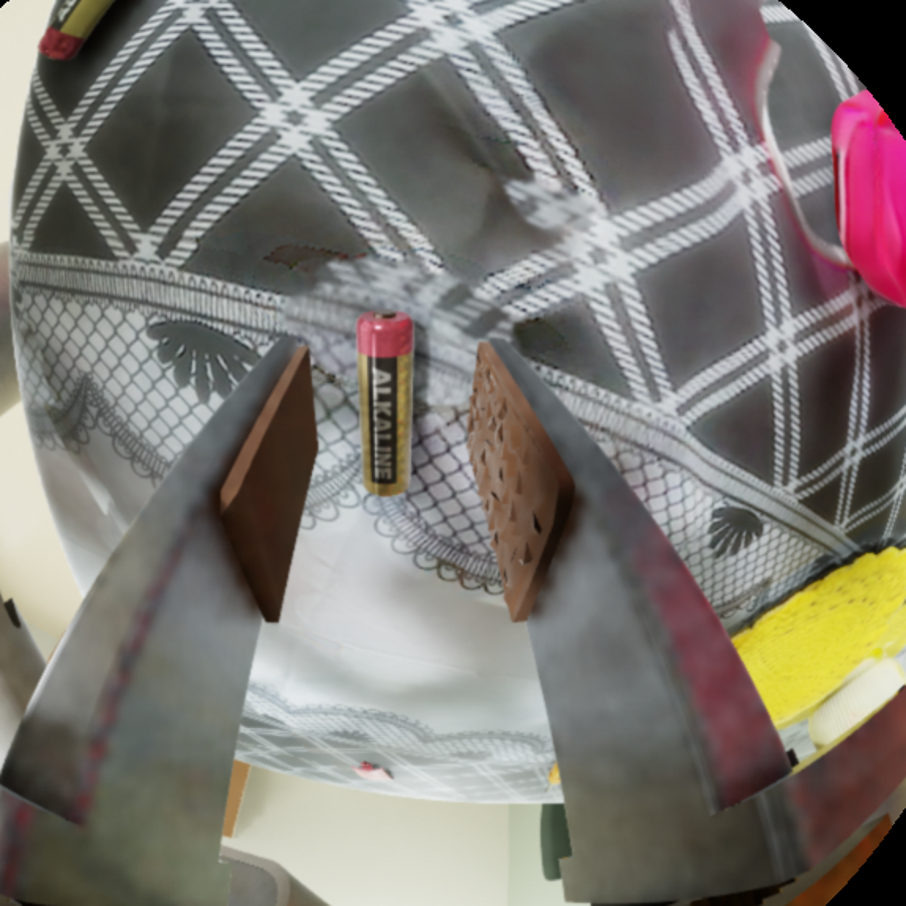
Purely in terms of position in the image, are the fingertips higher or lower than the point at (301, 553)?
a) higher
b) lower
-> a
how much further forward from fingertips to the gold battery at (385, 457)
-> 0.4 inches
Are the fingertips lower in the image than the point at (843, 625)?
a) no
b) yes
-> a
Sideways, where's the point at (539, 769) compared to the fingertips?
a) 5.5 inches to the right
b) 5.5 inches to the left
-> a
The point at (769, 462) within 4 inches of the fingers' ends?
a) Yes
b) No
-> b
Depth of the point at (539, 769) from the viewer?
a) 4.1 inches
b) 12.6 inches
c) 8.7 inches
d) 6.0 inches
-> b
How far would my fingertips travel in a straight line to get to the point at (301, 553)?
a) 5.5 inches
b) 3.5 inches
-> b
